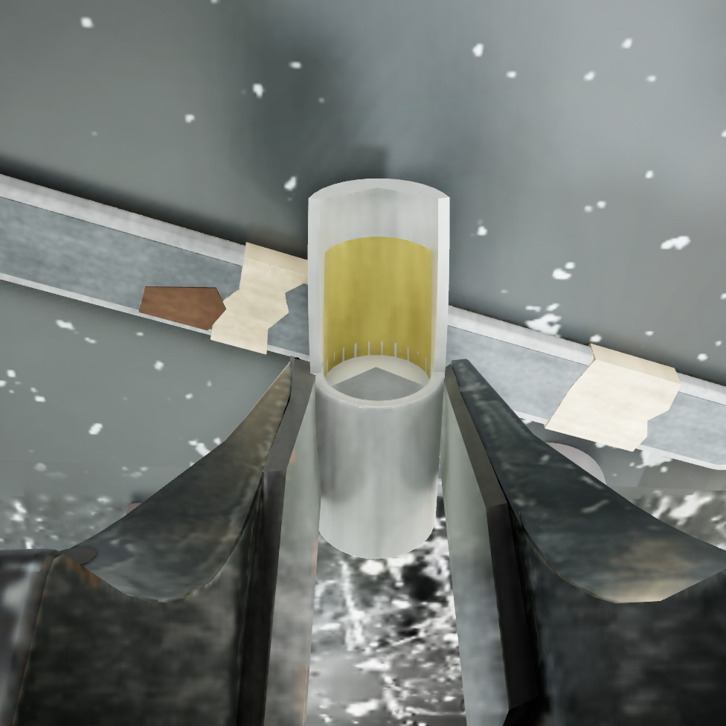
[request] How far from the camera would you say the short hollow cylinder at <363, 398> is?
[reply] Maybe 152 millimetres.
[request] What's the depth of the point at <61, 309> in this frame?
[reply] 170 millimetres or so.
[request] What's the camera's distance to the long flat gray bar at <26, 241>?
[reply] Somewhere near 153 millimetres.
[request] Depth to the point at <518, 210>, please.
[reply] Depth: 158 millimetres.
